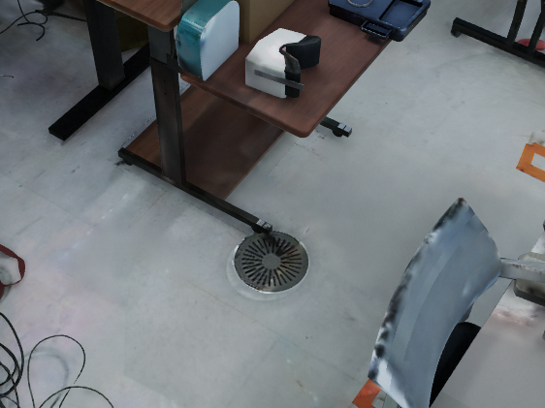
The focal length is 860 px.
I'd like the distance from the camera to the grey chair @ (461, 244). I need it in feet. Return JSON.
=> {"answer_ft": 5.8}
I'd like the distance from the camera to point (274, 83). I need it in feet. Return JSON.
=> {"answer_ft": 7.2}
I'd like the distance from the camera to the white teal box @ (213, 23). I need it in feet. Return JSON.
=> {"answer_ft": 7.1}
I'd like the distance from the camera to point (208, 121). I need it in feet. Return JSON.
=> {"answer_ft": 9.7}
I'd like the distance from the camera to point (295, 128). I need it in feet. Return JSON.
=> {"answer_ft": 7.1}
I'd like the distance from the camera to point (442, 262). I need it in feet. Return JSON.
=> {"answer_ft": 5.7}
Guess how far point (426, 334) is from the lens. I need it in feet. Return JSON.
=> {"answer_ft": 5.5}
